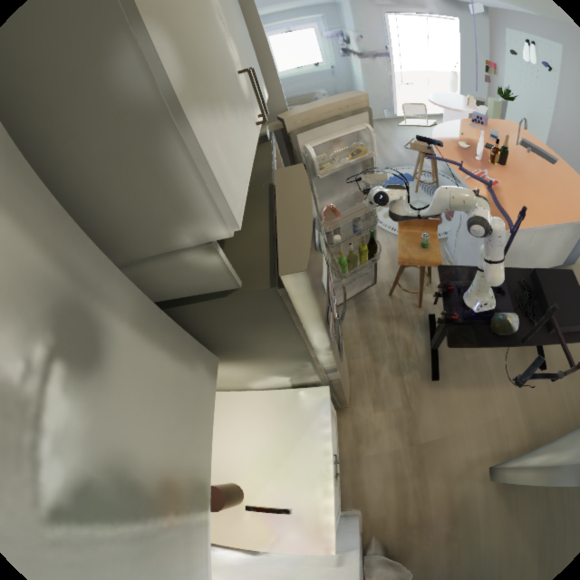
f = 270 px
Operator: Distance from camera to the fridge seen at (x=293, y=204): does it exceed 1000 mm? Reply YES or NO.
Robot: NO
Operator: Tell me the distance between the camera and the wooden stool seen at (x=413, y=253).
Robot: 1886 mm, roughly.
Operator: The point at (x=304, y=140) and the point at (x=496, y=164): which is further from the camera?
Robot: My answer is the point at (x=496, y=164).
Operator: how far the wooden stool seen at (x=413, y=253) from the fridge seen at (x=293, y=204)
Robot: Just about 1554 mm.
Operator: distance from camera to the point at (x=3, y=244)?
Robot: The depth is 219 mm.
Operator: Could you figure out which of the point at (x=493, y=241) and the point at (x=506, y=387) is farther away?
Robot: Looks like the point at (x=506, y=387).
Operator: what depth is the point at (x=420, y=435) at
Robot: I'd say 1664 mm.
